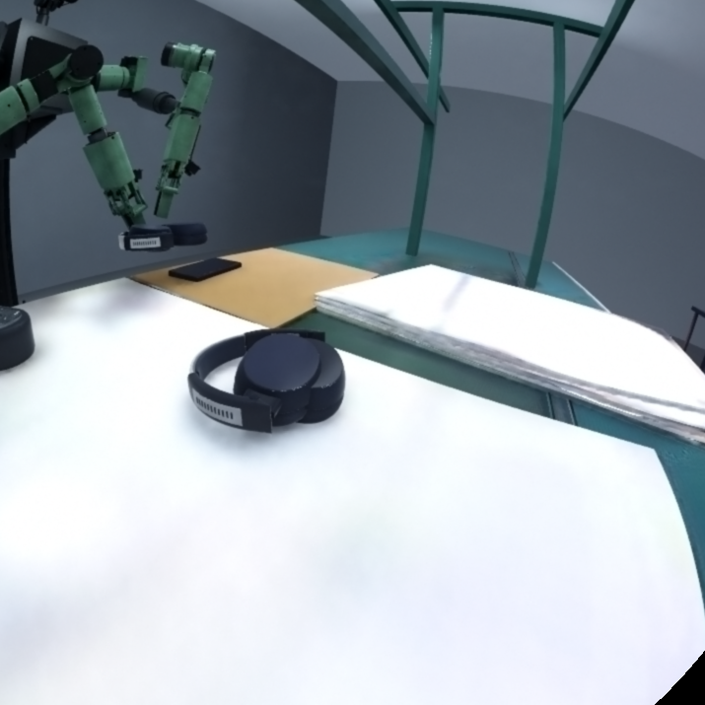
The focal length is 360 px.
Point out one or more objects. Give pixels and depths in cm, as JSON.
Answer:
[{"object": "dark headphones", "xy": [176, 235], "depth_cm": 55.7}, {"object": "black charging dock", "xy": [13, 339], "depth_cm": 25.4}]

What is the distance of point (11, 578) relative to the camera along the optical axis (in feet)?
0.351

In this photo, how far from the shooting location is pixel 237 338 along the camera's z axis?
37.3 cm

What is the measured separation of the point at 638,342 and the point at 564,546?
1.987 ft

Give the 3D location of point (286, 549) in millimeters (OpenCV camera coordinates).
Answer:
(-35, 120, 194)

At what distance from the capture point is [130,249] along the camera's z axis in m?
0.492

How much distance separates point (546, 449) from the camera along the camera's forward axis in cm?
32.8

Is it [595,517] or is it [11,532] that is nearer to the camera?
[11,532]

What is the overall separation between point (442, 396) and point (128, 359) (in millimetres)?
348

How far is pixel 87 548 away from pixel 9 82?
0.946 m

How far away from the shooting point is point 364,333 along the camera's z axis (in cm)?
53.8

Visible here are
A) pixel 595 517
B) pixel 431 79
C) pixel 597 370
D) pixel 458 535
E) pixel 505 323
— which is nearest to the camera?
pixel 458 535

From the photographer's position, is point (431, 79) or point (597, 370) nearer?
point (597, 370)

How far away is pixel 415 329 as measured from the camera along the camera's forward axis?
1.770ft

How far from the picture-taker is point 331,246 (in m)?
1.197

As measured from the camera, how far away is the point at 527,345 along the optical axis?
51.6 centimetres

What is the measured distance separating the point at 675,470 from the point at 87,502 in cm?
59.5

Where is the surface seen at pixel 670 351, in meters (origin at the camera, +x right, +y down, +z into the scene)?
(0.717, 0.018, 0.595)
